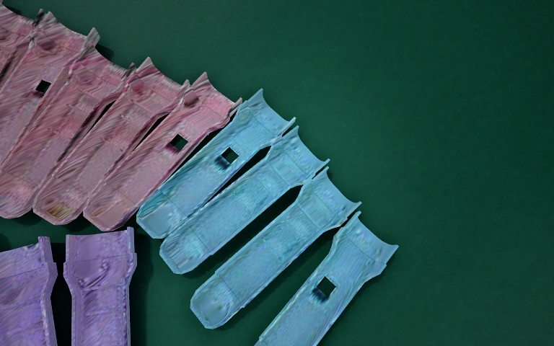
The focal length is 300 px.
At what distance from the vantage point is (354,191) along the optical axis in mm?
164

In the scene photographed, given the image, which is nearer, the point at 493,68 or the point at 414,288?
the point at 414,288

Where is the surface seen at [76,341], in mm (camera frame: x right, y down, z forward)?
(-77, 64, 116)

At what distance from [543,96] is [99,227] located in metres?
0.279

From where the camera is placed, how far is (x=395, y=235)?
159 mm

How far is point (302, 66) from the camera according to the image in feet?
0.605

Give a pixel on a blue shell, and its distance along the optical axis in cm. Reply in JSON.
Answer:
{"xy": [351, 260], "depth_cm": 15.0}

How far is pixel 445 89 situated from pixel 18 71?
23.9 centimetres

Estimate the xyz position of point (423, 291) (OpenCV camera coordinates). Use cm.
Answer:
(7.4, 6.0, 15.2)

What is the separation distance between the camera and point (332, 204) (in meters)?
0.157

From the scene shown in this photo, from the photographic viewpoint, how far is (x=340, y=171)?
0.546 ft

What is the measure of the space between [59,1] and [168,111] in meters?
0.100

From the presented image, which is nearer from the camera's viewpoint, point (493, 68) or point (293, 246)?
point (293, 246)

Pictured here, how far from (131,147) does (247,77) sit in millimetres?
75

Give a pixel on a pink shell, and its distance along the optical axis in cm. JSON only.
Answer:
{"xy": [58, 200], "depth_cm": 13.9}

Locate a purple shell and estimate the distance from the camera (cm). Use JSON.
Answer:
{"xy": [91, 265], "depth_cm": 13.2}

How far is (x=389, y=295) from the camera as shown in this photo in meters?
0.149

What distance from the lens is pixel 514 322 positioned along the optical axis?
0.506ft

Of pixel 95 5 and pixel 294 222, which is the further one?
pixel 95 5

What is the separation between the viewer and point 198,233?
144 millimetres
